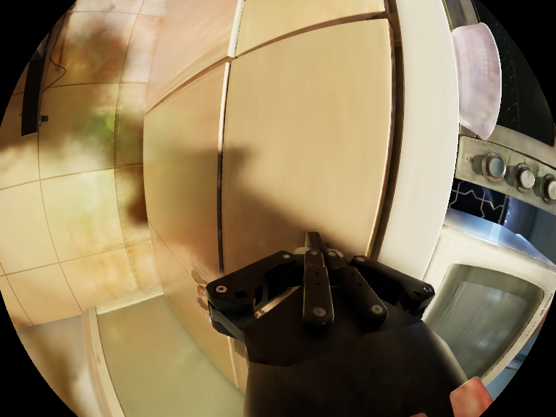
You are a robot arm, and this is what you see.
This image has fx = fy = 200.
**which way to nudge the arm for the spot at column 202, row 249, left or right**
left

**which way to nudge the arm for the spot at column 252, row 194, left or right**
left

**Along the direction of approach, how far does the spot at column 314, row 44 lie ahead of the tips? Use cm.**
1.2 centimetres

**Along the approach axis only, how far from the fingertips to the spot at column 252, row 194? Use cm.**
5.8 centimetres

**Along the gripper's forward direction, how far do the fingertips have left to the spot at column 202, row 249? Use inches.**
5.8 inches

